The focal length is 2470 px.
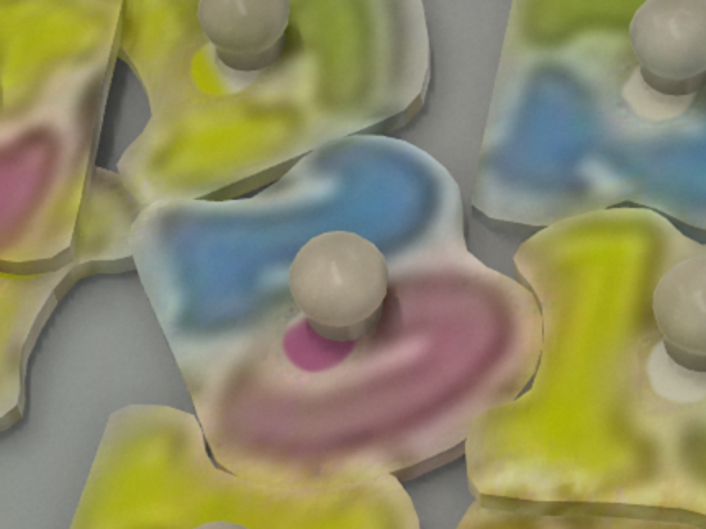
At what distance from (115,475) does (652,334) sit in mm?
64

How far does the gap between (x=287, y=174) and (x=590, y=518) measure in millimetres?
60

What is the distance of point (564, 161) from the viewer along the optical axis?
30.1cm

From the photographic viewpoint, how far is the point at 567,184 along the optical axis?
0.299m

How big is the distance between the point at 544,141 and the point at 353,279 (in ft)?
0.117

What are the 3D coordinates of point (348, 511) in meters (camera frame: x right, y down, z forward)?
(-0.001, 0.028, 0.277)

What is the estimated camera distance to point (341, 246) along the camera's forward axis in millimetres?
284

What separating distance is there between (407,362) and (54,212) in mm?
48

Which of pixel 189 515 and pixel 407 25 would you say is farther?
pixel 407 25

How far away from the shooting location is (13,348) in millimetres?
293

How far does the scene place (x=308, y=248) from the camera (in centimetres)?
28.5

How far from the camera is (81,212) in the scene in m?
0.301

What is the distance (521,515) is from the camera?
0.900ft

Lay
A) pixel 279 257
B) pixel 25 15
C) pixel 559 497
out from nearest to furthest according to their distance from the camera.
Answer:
pixel 559 497 → pixel 279 257 → pixel 25 15

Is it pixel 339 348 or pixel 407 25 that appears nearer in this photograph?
pixel 339 348

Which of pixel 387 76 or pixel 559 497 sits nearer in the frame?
pixel 559 497

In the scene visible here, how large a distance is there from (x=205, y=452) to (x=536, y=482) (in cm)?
3.8

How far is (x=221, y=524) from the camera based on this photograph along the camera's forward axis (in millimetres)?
267

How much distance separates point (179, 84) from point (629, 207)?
60mm

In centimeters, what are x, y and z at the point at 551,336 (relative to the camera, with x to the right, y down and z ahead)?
(2.3, 0.8, 28.5)

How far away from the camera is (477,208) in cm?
29.8

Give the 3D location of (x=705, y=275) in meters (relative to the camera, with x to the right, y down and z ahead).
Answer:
(0.039, 0.001, 0.276)

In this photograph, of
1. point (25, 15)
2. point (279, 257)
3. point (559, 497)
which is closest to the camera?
point (559, 497)
